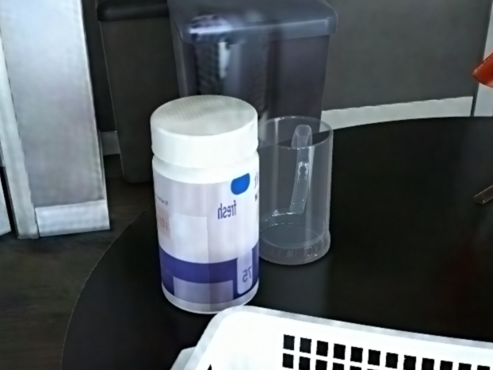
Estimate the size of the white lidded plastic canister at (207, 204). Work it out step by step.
Real size ≈ 22.8 cm
Opposite edges: (203, 95), (211, 313)
Apparent size = √((211 - 203)² + (313 - 95)²) = 218 px
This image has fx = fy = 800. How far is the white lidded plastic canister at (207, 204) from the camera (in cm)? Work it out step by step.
Depth = focal length × real size / apparent size = 800 × 22.8 / 218 = 83.7 cm
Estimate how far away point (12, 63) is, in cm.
219.0
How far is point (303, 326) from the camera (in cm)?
66.5
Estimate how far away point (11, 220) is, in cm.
259.2
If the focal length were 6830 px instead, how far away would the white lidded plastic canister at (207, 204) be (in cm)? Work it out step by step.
Depth = focal length × real size / apparent size = 6830 × 22.8 / 218 = 714.3 cm
